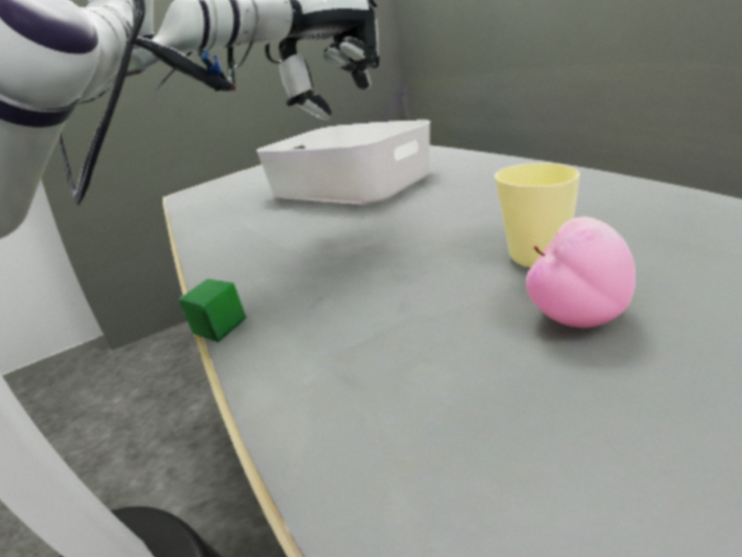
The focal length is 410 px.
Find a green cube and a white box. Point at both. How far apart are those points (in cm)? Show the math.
Green cube: at (205, 306), depth: about 30.4 cm
White box: at (327, 173), depth: about 60.6 cm
Gap in the image plane: about 15.6 cm
Depth gap = 60.6 - 30.4 = 30.2 cm
Straight-line distance = sqrt(gap in the image plane^2 + depth gap^2) = sqrt(15.6^2 + 30.2^2) = 34.0 cm
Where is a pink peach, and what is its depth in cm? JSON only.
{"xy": [570, 274], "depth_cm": 24.6}
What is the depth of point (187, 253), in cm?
52.7
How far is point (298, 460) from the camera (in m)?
0.200
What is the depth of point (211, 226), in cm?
62.5
